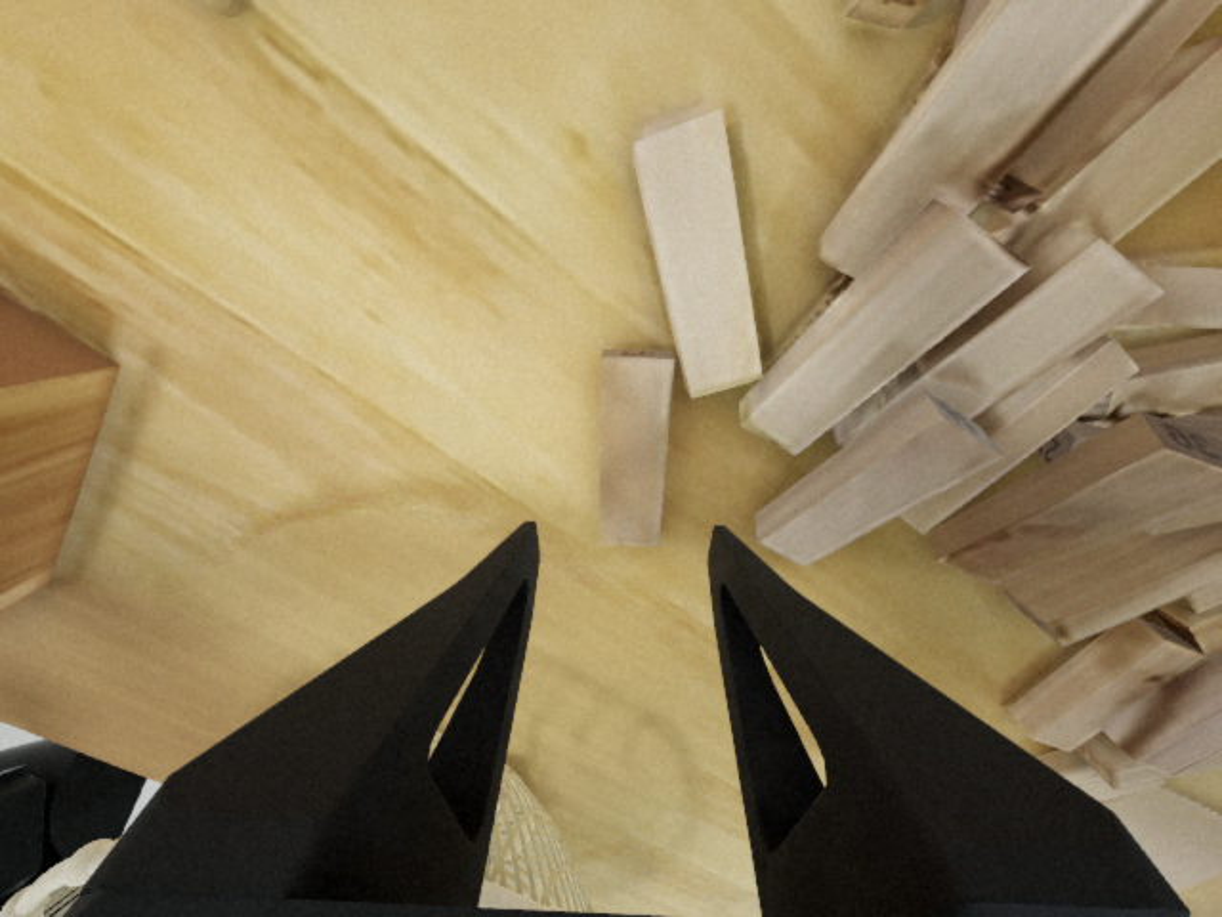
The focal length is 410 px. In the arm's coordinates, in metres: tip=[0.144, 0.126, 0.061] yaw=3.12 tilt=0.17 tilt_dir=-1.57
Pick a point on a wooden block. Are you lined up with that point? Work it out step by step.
Wooden block: at (1066, 505)
Where the gripper would land: (624, 493)
Error right in the picture ≈ 0.121 m
Error up in the picture ≈ 0.011 m (measured parallel to the ground, though from here the point appears below the landing spot)
Picture right, in the arm's axes = (cos(yaw), sin(yaw)) = (cos(3.12), sin(3.12)) = (-1.000, 0.022)
Picture up, in the arm's axes = (-sin(yaw), cos(yaw)) = (-0.022, -1.000)
Move = error right · picture right + error up · picture up = 0.121 · (-1.000, 0.022) + 0.011 · (-0.022, -1.000) = (-0.121, -0.008) m
Goal = tip + move = (0.144, 0.126) + (-0.121, -0.008) = (0.023, 0.118) m
Distance to move = √((-0.121)² + (-0.008)²) = 0.121 m
Lined up (within 0.02 m)? 0.121 ≥ 0.02, so no
